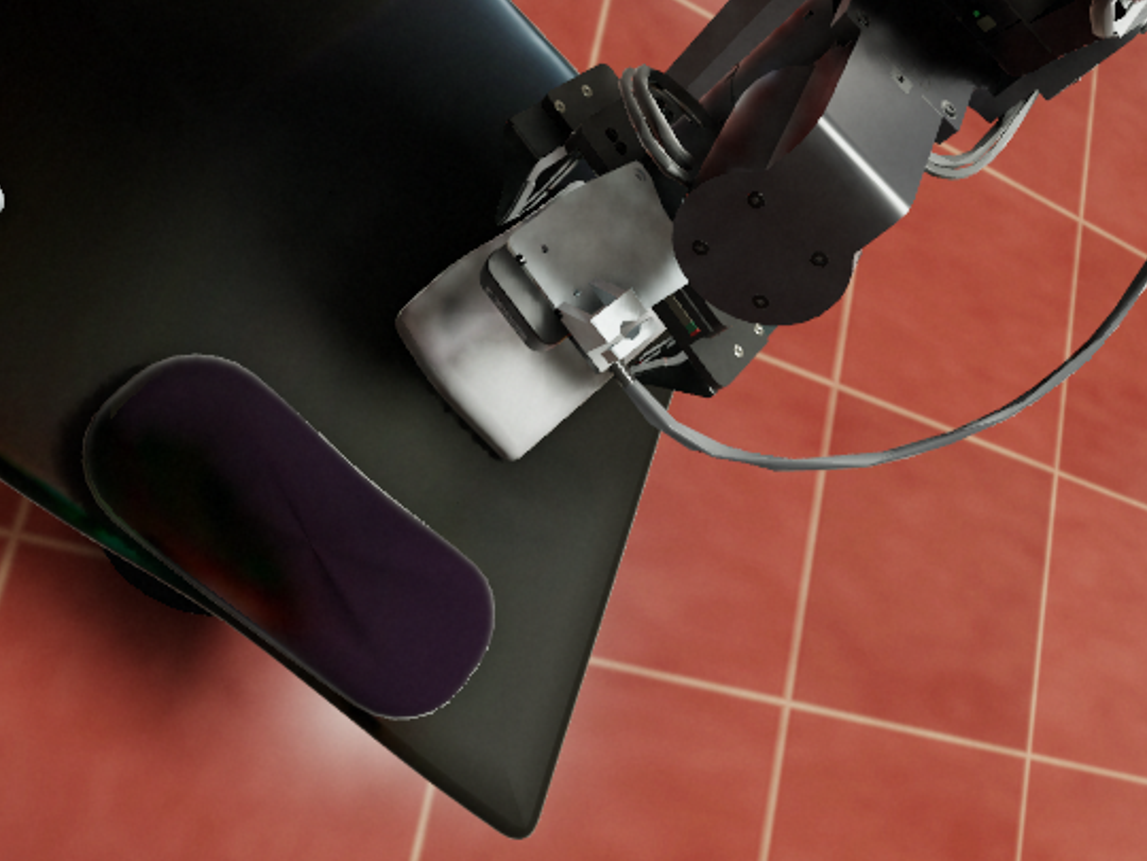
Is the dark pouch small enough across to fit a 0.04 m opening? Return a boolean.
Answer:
false
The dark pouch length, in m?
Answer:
0.192
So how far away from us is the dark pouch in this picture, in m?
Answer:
0.374
